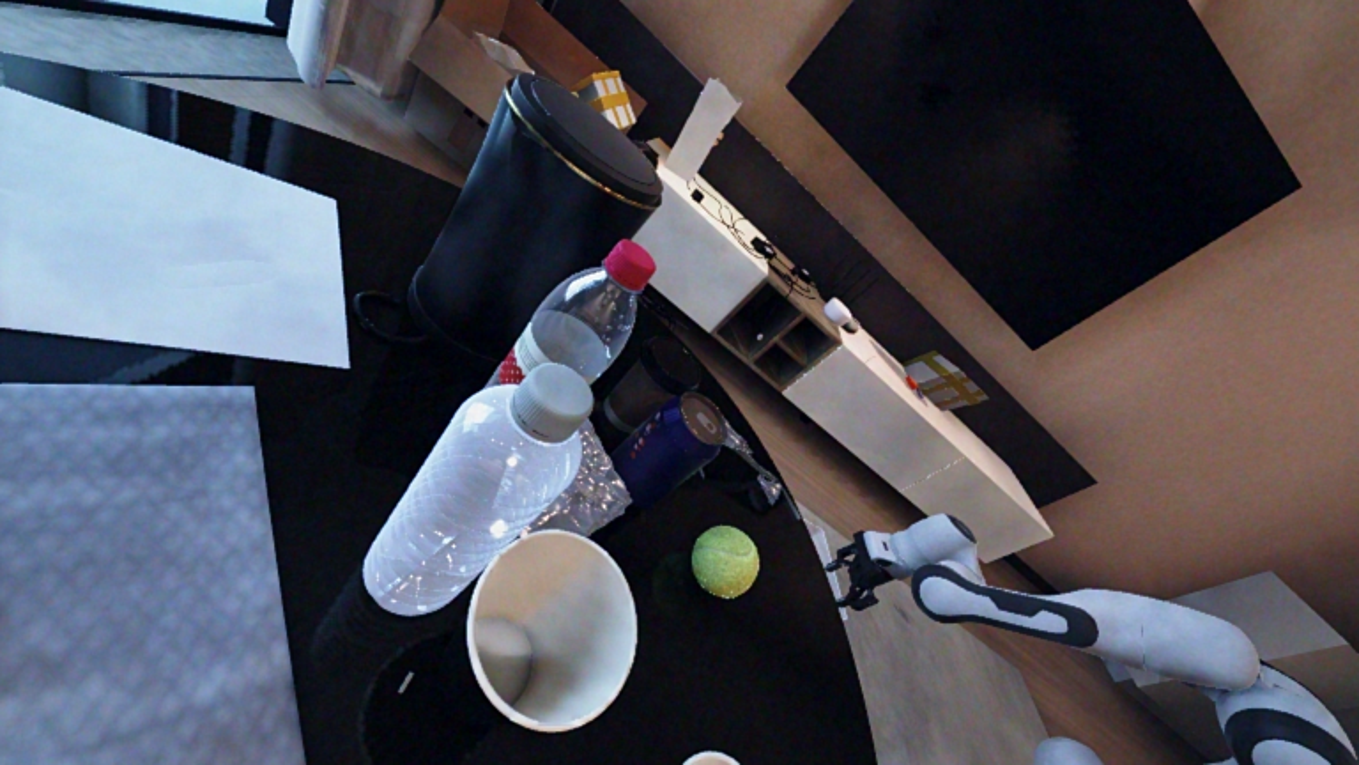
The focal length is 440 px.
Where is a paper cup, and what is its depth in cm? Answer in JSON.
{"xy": [563, 661], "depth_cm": 26.2}
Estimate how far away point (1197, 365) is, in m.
1.80
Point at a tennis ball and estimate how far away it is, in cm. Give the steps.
Location: (731, 551)
Opposite edges: (693, 545), (755, 576)
Size in the image = √((755 − 693)² + (576 − 545)²) = 69 px
Actual size ≈ 6.1 cm
Depth = focal length × actual size ÷ size in the image = 440 × 6.1 ÷ 69 = 38.9 cm
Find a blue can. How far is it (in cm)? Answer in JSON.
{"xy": [683, 443], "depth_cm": 36.2}
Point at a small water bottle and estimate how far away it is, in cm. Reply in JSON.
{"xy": [499, 494], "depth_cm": 17.7}
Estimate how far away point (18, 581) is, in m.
0.18
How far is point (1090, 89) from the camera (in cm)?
134.7
